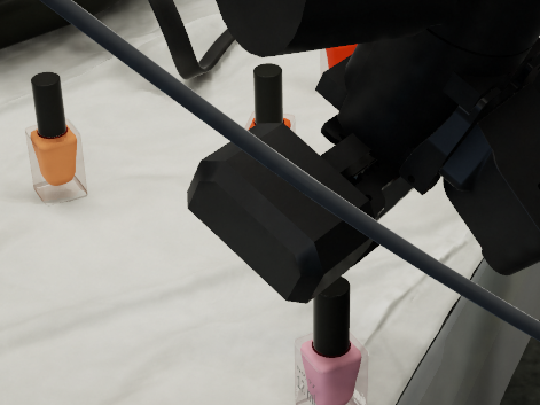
### Let me know the depth of pixel x=137, y=192.
79.9cm

### Please report the distance between the lens and the pink nail polish seen at x=329, y=395.
60.8cm

### Camera distance of pixel x=146, y=28?
99.1cm

### Which would the camera see as farther away: the light orange nail polish seen at x=69, y=180 or pixel x=206, y=365?
The light orange nail polish seen at x=69, y=180

### Which is the far one, pixel x=214, y=182 or pixel x=84, y=386?
Pixel x=84, y=386

### What is the depth value of pixel x=419, y=280?
71.8cm

